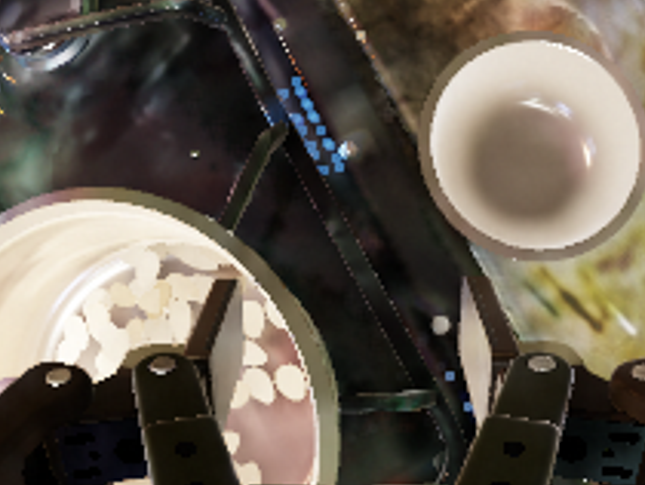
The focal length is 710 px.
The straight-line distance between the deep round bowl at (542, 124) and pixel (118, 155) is 266 mm.
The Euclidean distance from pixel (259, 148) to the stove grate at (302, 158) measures 31 mm.
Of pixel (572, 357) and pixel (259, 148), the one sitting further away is pixel (259, 148).
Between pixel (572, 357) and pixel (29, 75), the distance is 423 mm.
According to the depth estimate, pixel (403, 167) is 403 mm from the camera.
